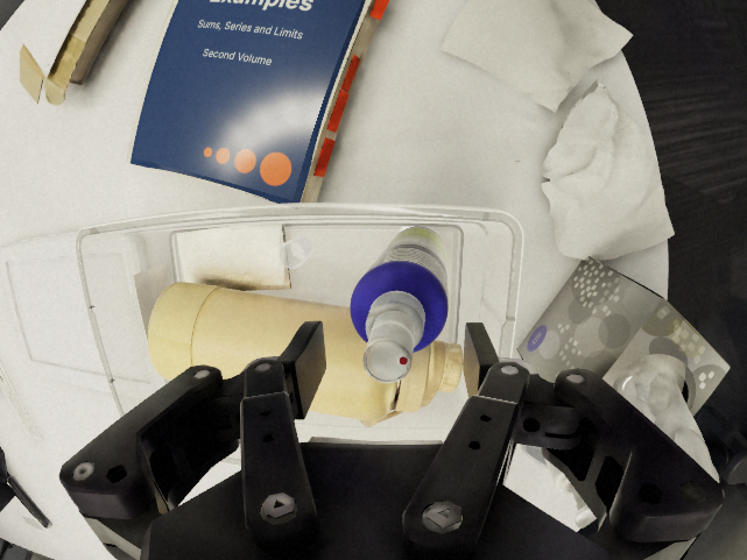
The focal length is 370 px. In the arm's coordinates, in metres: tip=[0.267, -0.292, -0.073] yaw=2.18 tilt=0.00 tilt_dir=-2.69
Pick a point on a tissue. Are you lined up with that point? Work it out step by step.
Tissue: at (494, 33)
Going straight down, the gripper lands at: (395, 320)
Gap right in the image ≈ 0.077 m
Gap up in the image ≈ 0.198 m
Image right, in the arm's axes = (cos(yaw), sin(yaw)) = (cos(2.18), sin(2.18)) = (-0.572, 0.820)
Image up, in the arm's axes = (-sin(yaw), cos(yaw)) = (-0.820, -0.572)
Move = gap right · image right + gap up · image up = 0.077 · (-0.572, 0.820) + 0.198 · (-0.820, -0.572) = (-0.206, -0.050) m
New position = tip + move = (0.267, -0.292) + (-0.206, -0.050) = (0.061, -0.342) m
Length of the move = √((-0.206)² + (-0.050)²) = 0.212 m
Lined up (within 0.02 m)? 0.212 ≥ 0.02, so no
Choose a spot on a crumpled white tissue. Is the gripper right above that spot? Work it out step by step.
Crumpled white tissue: at (593, 199)
Going straight down, the gripper lands at: (395, 320)
Gap right in the image ≈ 0.153 m
Gap up in the image ≈ 0.054 m
Image right, in the arm's axes = (cos(yaw), sin(yaw)) = (cos(2.18), sin(2.18)) = (-0.572, 0.820)
Image up, in the arm's axes = (-sin(yaw), cos(yaw)) = (-0.820, -0.572)
Move = gap right · image right + gap up · image up = 0.153 · (-0.572, 0.820) + 0.054 · (-0.820, -0.572) = (-0.132, 0.095) m
New position = tip + move = (0.267, -0.292) + (-0.132, 0.095) = (0.135, -0.197) m
Length of the move = √((-0.132)² + 0.095²) = 0.163 m
Lined up (within 0.02 m)? 0.163 ≥ 0.02, so no
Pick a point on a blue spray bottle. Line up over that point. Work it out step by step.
Blue spray bottle: at (424, 256)
Going straight down, the gripper lands at: (395, 320)
Gap right in the image ≈ 0.015 m
Gap up in the image ≈ 0.020 m
Image right, in the arm's axes = (cos(yaw), sin(yaw)) = (cos(2.18), sin(2.18)) = (-0.572, 0.820)
Image up, in the arm's axes = (-sin(yaw), cos(yaw)) = (-0.820, -0.572)
Move = gap right · image right + gap up · image up = 0.015 · (-0.572, 0.820) + 0.020 · (-0.820, -0.572) = (-0.025, 0.001) m
New position = tip + move = (0.267, -0.292) + (-0.025, 0.001) = (0.242, -0.291) m
Length of the move = √((-0.025)² + 0.001²) = 0.025 m
Lined up already (within 0.02 m)? 0.025 ≥ 0.02, so no
